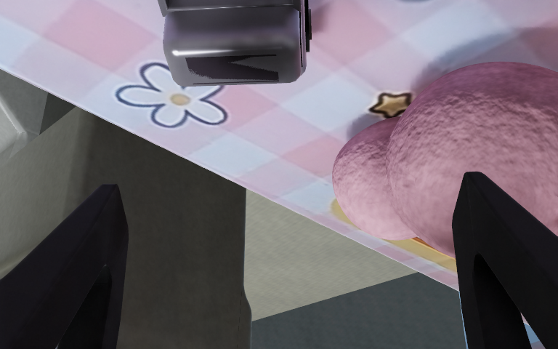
**Going 30 centimeters along the direction the fingers point: short of point (229, 311) still? True or false?**
false

**Measure the sideways offset of point (66, 123) from the jaws. Reply in plain English.**
Approximately 16.4 centimeters to the left.

**How far are the pincers' tips from point (171, 326)? Reply in plain English.**
Approximately 37.4 centimeters.

**Which way to point (229, 311) from the tool tip, left or right? Reply in plain English.**
left

**Measured only along the gripper's pointing direction, how far away from the fingertips is point (66, 123)? Reply in plain English.**
Still 30.6 centimeters.

